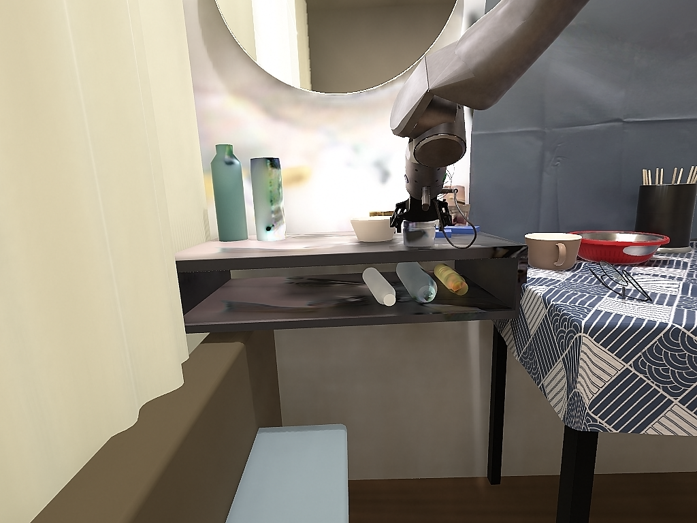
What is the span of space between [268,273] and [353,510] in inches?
29.40

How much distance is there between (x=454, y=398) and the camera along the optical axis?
1.078 metres

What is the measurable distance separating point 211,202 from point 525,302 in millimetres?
818

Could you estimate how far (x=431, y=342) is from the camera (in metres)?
1.043

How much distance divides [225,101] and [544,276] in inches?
34.27

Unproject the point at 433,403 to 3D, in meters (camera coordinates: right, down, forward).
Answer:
(0.264, 0.442, 1.083)

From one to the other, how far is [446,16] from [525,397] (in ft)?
3.536

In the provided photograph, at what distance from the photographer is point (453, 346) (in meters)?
1.045

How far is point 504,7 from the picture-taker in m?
0.298

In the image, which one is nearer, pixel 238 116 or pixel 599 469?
pixel 238 116

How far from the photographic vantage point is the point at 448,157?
16.18 inches

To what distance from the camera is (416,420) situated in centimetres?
109.5

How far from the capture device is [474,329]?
103.3 cm

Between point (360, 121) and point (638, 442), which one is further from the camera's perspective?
point (638, 442)

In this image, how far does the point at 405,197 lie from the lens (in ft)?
3.152

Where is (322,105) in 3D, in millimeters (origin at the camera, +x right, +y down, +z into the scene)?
(-69, -412, 917)

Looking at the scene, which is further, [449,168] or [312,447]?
[449,168]
